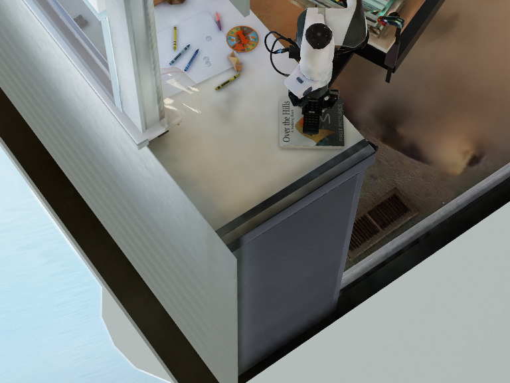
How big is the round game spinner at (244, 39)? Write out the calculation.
True size ~ 9.8 cm
Edges: (225, 39), (258, 39)
Apparent size = 258 - 225 = 33 px
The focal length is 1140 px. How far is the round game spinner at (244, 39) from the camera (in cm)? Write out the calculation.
Depth = focal length * true size / apparent size = 1140 * 9.8 / 33 = 338.5 cm
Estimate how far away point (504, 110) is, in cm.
457.6
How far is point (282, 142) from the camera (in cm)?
319.9
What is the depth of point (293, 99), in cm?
313.3
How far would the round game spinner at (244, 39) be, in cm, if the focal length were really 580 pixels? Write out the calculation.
Depth = focal length * true size / apparent size = 580 * 9.8 / 33 = 172.2 cm
